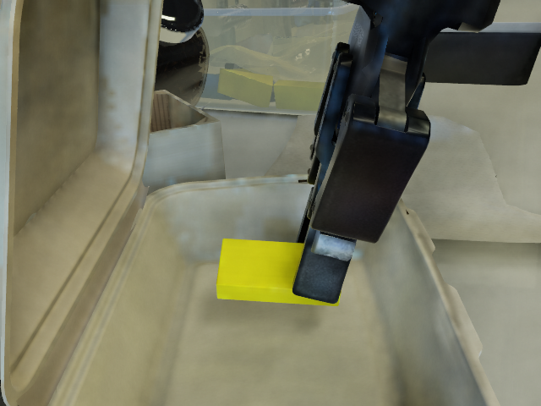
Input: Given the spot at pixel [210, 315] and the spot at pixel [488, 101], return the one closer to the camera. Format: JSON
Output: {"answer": "spot at pixel [210, 315]"}
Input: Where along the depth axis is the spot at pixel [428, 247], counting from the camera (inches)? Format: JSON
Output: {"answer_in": 11.8}
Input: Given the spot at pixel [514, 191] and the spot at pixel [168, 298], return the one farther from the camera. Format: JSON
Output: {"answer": "spot at pixel [514, 191]"}
